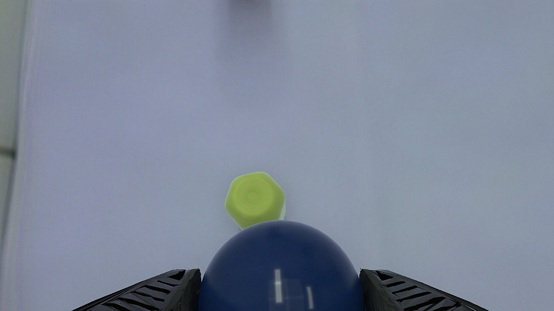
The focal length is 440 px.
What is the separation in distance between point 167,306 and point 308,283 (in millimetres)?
25

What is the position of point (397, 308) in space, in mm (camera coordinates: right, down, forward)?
(21, 26, 75)

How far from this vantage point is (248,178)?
0.142 meters

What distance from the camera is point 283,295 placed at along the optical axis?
0.078 meters

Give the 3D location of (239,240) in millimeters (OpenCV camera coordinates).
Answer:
(-7, 17, 88)

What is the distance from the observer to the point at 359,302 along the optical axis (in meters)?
0.086

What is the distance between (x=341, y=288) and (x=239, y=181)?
0.067 metres

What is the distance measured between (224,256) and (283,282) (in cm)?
1.4

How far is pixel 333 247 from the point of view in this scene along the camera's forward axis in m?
0.088

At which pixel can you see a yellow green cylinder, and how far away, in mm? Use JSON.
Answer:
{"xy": [254, 194], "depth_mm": 141}

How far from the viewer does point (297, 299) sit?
0.254ft

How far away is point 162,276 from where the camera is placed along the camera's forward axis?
89mm

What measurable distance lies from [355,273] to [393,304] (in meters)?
0.013

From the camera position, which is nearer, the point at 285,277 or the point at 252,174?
the point at 285,277

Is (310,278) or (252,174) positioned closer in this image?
(310,278)

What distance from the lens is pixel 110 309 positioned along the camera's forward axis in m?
0.075

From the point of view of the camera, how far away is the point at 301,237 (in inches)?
3.39
